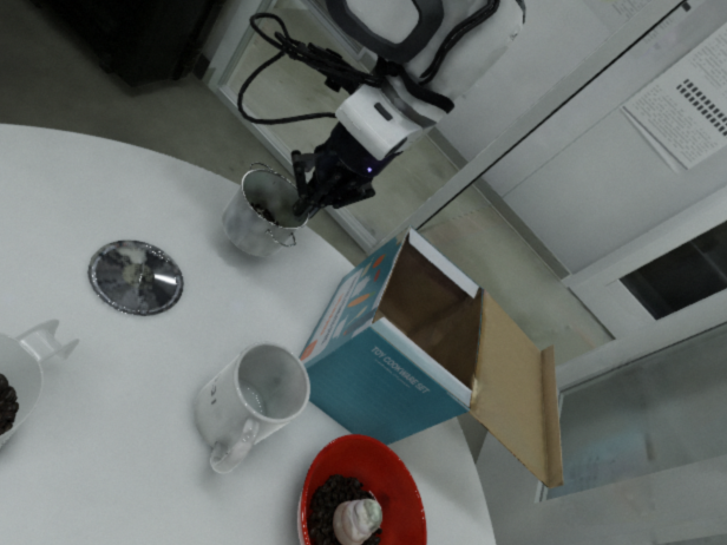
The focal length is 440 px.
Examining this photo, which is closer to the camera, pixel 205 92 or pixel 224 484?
pixel 224 484

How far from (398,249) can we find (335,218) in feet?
5.007

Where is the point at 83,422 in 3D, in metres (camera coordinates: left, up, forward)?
(0.248, -0.133, 0.391)

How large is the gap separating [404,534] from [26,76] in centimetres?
175.0

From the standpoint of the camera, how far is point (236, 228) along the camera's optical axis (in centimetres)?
54.6

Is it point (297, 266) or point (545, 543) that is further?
point (545, 543)

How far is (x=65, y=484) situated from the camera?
0.361 meters

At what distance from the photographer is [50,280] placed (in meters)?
0.438

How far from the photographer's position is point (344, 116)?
414mm

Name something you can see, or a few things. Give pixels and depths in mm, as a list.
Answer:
- cardboard box (443, 339): 640 mm
- silver pot (272, 192): 605 mm
- white mug (227, 401): 405 mm
- red bowl (410, 514): 502 mm

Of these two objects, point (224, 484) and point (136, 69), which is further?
point (136, 69)

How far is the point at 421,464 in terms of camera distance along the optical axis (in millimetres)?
613

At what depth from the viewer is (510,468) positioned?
5.138ft

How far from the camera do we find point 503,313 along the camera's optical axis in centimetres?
66.3

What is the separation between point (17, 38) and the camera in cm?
149.1

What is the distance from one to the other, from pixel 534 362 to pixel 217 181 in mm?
546

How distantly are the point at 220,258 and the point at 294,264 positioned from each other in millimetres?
120

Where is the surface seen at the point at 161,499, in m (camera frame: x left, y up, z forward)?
(0.181, -0.203, 0.397)
